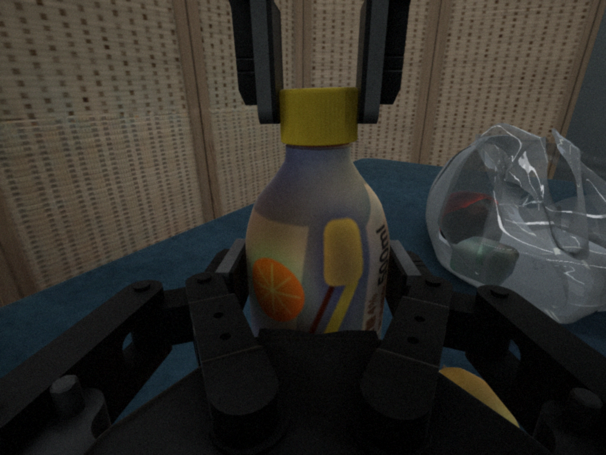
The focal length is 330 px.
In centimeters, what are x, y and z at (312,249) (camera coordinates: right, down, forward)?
(0.3, 0.7, 11.3)

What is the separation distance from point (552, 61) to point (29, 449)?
159.8 cm

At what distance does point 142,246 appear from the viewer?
85.9 centimetres

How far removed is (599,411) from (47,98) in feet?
2.74

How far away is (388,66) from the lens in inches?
4.28

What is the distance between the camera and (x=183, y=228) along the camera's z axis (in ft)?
3.13

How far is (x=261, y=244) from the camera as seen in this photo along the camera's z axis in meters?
0.12

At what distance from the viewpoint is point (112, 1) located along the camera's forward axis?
27.04 inches

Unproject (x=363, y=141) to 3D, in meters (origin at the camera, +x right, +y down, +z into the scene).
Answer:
(0.251, -0.357, 1.372)

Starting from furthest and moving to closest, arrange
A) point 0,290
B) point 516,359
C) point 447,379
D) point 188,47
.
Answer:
point 188,47, point 0,290, point 516,359, point 447,379

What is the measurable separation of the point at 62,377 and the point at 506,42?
1539 millimetres

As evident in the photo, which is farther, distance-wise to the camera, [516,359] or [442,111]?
[442,111]

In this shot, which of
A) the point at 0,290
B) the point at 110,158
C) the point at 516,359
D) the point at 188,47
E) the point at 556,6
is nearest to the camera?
the point at 516,359

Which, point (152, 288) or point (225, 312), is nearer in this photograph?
point (225, 312)

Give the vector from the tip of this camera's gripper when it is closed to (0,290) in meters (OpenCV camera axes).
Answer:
(-0.572, 0.103, 0.463)

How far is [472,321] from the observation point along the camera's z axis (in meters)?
0.10

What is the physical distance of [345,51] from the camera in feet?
4.03

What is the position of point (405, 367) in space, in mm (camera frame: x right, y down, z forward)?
(19, 26, 62)

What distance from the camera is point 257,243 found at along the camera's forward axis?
12.4 centimetres

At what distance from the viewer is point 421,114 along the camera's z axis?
133.5cm

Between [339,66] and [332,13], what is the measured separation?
0.566 feet

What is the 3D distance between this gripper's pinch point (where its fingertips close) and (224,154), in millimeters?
940

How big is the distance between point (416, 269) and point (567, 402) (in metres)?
0.06

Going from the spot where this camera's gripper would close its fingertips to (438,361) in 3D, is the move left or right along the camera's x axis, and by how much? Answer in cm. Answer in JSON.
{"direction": "right", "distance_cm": 2.1}

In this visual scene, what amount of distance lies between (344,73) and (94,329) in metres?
1.34

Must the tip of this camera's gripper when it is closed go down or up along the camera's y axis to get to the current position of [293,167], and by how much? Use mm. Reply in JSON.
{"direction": "up", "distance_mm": 38}

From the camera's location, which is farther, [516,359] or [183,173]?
[183,173]
